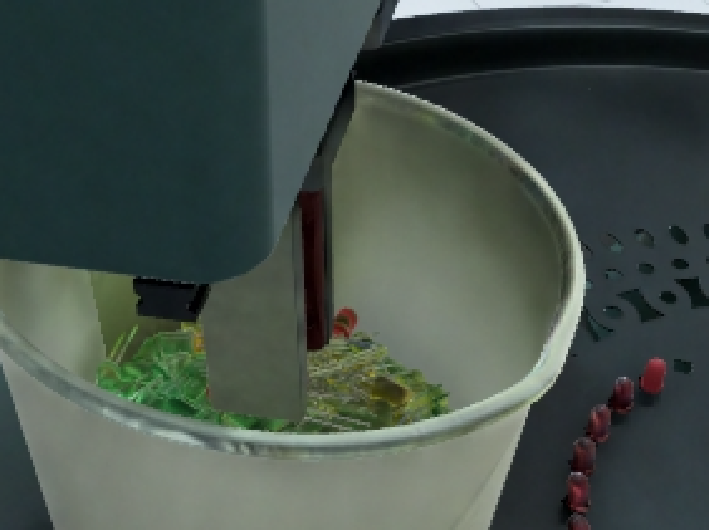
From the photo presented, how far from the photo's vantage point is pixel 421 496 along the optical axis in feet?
0.699

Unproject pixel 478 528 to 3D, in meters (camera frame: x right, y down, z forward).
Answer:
(0.023, 0.048, 0.239)

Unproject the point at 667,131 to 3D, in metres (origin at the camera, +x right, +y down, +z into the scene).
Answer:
(0.103, -0.044, 0.435)

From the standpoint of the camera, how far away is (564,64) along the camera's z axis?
463 millimetres

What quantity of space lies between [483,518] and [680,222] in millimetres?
184

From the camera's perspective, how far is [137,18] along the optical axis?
131 mm

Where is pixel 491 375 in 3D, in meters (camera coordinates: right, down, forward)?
(0.028, 0.023, 0.273)

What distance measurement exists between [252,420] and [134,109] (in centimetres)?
14.2

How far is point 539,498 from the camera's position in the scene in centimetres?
30.6

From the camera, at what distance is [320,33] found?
165 millimetres

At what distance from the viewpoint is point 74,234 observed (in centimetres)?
15.0

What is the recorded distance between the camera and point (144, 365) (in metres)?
0.282

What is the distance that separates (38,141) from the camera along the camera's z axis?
14.3 cm

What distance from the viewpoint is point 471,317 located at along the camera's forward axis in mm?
278

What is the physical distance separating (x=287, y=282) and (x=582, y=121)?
0.230 m
